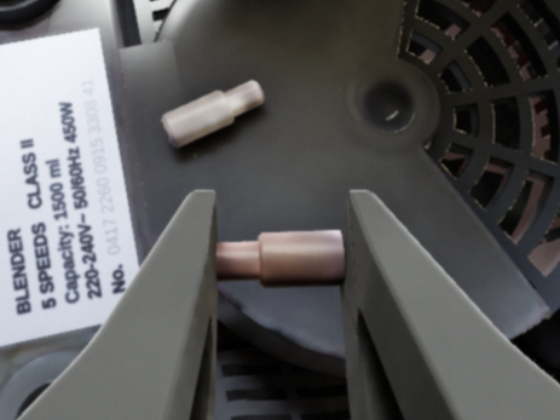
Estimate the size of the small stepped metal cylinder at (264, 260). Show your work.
Real span ≈ 1.6 cm
Edges: (216, 262), (345, 257)
Span in the image = sqrt((345 - 216)^2 + (262 - 257)^2) = 129 px
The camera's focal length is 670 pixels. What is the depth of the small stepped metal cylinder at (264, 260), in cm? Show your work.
Depth = focal length * real span / span in the image = 670 * 1.6 / 129 = 8.3 cm
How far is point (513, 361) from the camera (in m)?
0.050
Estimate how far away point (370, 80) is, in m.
0.130
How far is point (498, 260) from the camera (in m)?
0.122
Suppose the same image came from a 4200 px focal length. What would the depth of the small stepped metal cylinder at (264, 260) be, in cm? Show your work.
Depth = focal length * real span / span in the image = 4200 * 1.6 / 129 = 52.1 cm
